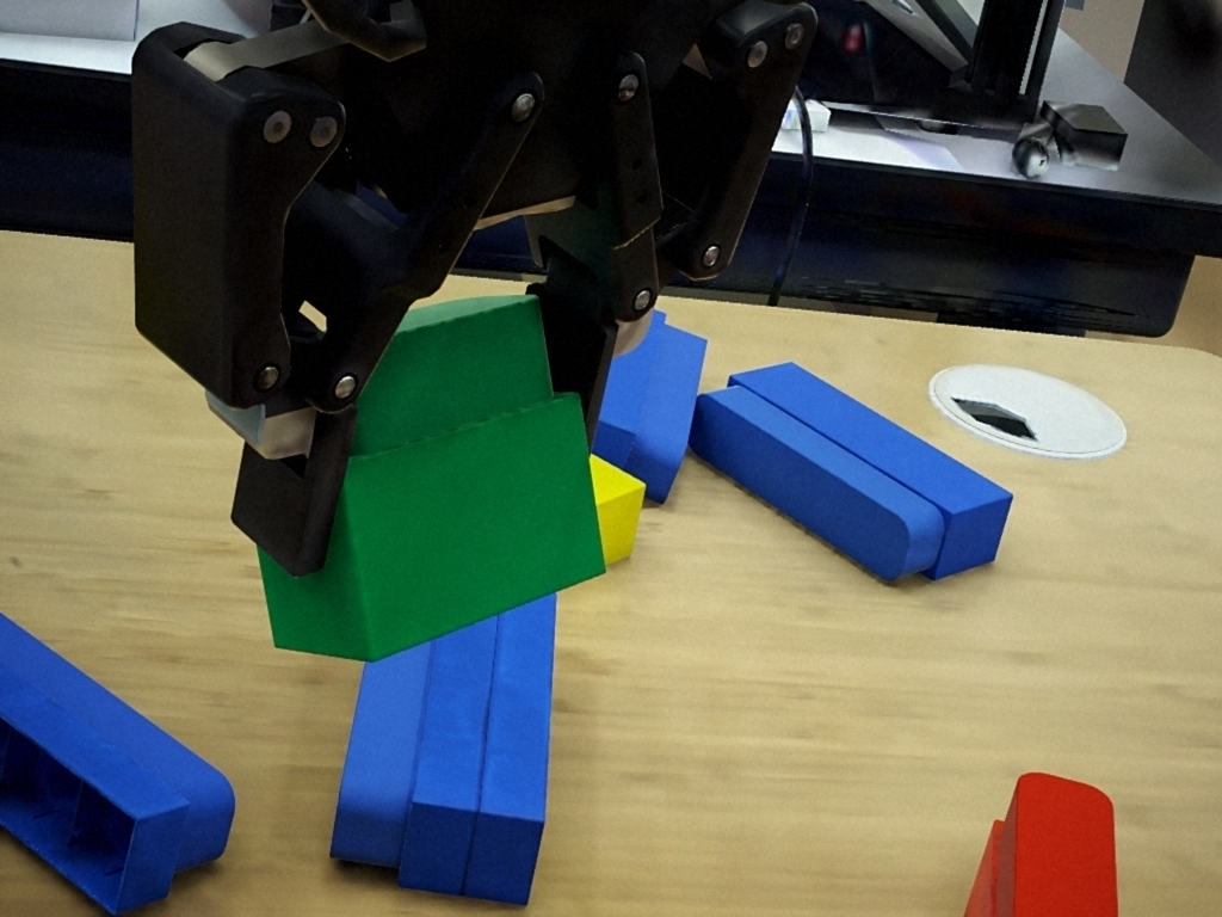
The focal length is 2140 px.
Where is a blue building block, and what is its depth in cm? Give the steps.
Pixel: (430, 820)
Edge pixels: (420, 747), (484, 756)
Size in the image = √((484 - 420)² + (756 - 747)²) = 65 px
Actual size ≈ 1.9 cm
Depth = focal length · actual size / size in the image = 2140 · 1.9 / 65 = 62.6 cm
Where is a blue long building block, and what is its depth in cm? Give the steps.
Pixel: (493, 875)
Edge pixels: (485, 742), (548, 750)
Size in the image = √((548 - 485)² + (750 - 742)²) = 64 px
Actual size ≈ 1.9 cm
Depth = focal length · actual size / size in the image = 2140 · 1.9 / 64 = 63.5 cm
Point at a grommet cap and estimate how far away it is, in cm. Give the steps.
Pixel: (1075, 423)
Edge pixels: (935, 382), (1121, 435)
Size in the image = √((1121 - 935)² + (435 - 382)²) = 193 px
Actual size ≈ 8.9 cm
Depth = focal length · actual size / size in the image = 2140 · 8.9 / 193 = 98.7 cm
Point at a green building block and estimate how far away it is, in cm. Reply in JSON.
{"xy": [470, 485], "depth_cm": 41.0}
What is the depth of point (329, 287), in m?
0.367
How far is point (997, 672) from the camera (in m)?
0.780
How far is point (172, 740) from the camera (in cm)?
60.9
